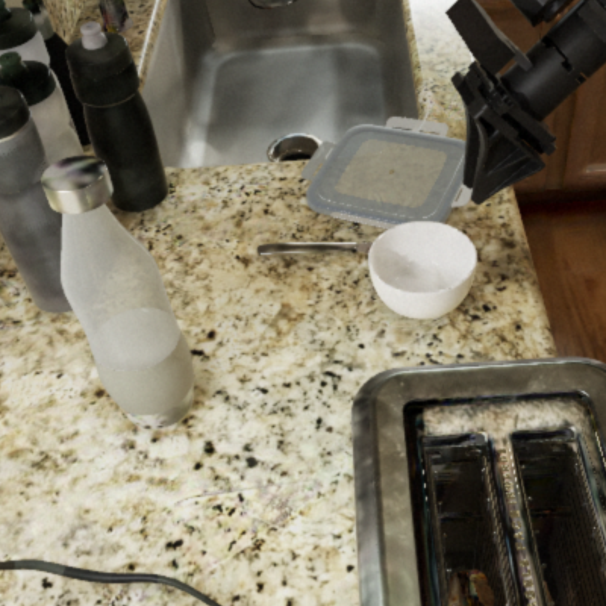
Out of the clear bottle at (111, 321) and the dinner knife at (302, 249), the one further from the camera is the dinner knife.
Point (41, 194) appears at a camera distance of 79.5 centimeters.
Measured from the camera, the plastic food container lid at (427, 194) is 95.7 centimeters away.
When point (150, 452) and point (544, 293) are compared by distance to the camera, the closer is point (150, 452).
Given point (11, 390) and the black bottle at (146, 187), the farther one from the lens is the black bottle at (146, 187).
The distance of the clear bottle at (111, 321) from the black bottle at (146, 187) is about 35.7 centimeters.
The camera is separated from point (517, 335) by 80.9 centimeters.
